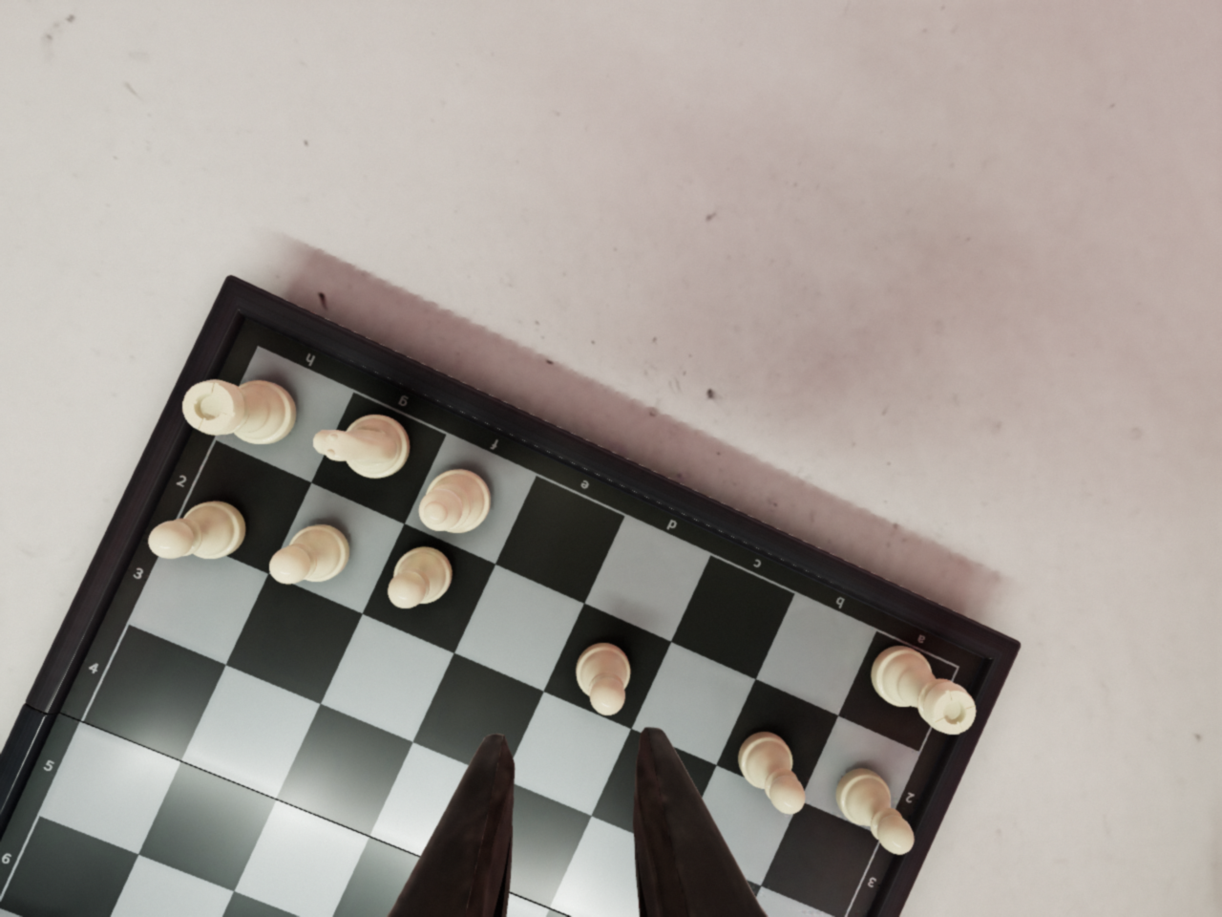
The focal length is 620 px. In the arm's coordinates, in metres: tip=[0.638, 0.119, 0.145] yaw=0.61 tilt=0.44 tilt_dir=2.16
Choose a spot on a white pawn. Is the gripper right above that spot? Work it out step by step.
White pawn: at (865, 809)
Going straight down, the gripper lands at: (569, 621)
Gap right in the picture ≈ 0.083 m
Gap up in the picture ≈ -0.049 m
Picture right, in the arm's axes = (cos(yaw), sin(yaw)) = (cos(0.61), sin(0.61)) = (0.820, 0.573)
Picture up, in the arm's axes = (-sin(yaw), cos(yaw)) = (-0.573, 0.820)
Move = gap right × picture right + gap up × picture up = 0.083 × (0.820, 0.573) + (-0.049) × (-0.573, 0.820) = (0.096, 0.007) m
Goal = tip + move = (0.638, 0.119) + (0.096, 0.007) = (0.734, 0.126) m
Length of the move = √(0.096² + 0.007²) = 0.096 m
Lined up (within 0.02 m)? 0.096 ≥ 0.02, so no
